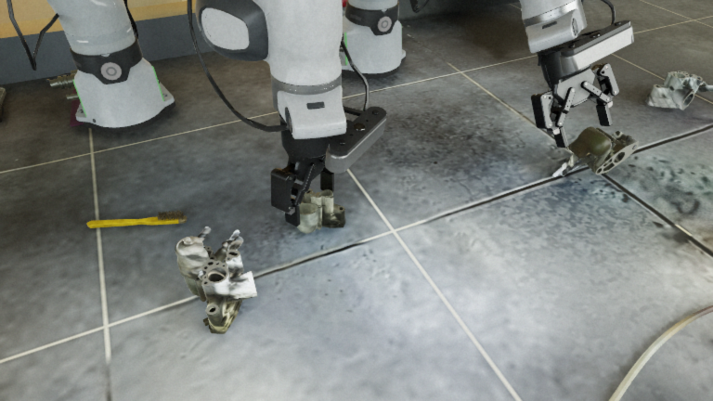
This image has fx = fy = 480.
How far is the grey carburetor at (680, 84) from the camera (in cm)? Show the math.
Physical span ≈ 7.7 cm
Opposite edges: (677, 108), (682, 71)
Span in pixels = √((682 - 677)² + (108 - 71)²) = 37 px
Depth = focal length × physical span / span in pixels = 480 × 7.7 / 37 = 99.9 cm
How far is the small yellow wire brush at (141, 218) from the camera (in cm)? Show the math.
Physical span ≈ 15.2 cm
Opposite edges: (87, 222), (186, 216)
Span in pixels = √((186 - 87)² + (222 - 216)²) = 99 px
Depth = focal length × physical span / span in pixels = 480 × 15.2 / 99 = 73.7 cm
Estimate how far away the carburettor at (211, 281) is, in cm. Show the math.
Physical span ≈ 7.8 cm
Opposite edges: (190, 291), (243, 267)
Span in pixels = √((243 - 190)² + (291 - 267)²) = 58 px
Depth = focal length × physical span / span in pixels = 480 × 7.8 / 58 = 64.6 cm
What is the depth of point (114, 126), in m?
0.922
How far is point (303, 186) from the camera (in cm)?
65.8
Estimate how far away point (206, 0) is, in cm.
53.5
